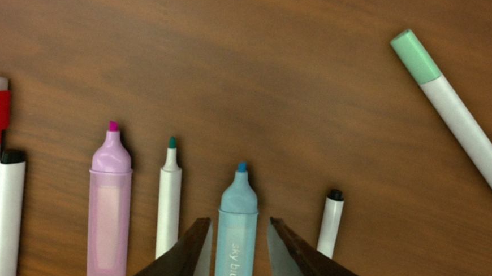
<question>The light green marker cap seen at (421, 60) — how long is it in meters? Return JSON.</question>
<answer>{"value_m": 0.031}</answer>
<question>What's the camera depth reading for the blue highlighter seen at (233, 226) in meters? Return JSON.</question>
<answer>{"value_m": 0.179}</answer>
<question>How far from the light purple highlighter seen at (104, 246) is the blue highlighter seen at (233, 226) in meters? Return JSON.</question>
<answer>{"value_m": 0.078}</answer>
